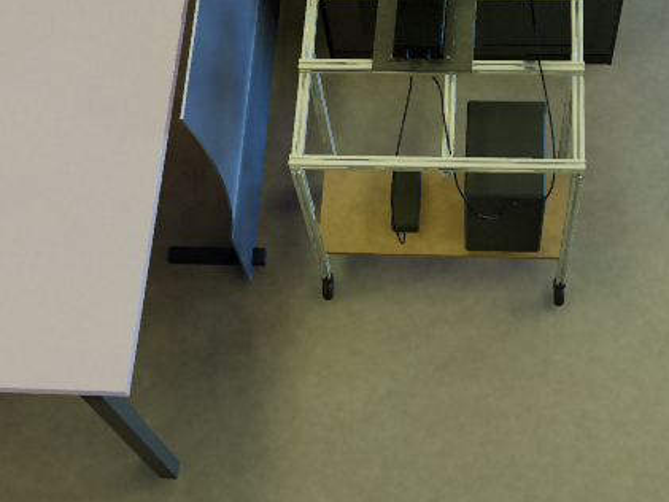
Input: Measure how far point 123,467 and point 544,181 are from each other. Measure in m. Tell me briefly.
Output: Straight-line distance, point 123,467 to point 544,181: 1.10 meters.
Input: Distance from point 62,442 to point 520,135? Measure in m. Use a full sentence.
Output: The distance of point 520,135 from point 62,442 is about 1.21 meters.
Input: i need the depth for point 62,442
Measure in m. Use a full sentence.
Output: As far as I can tell, point 62,442 is 2.64 meters from the camera.
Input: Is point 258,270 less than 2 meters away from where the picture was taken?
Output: nope
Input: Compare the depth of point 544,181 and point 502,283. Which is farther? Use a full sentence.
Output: Between point 544,181 and point 502,283, the one lying at greater depth is point 502,283.
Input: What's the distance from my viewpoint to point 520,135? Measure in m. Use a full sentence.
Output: Along the camera's viewing axis, point 520,135 is 2.35 meters out.
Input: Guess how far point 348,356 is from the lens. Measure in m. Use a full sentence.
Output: From the viewpoint of this photo, point 348,356 is 2.65 meters away.
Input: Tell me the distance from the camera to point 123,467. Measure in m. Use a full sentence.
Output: Relative to the camera, point 123,467 sits at a depth of 2.60 meters.
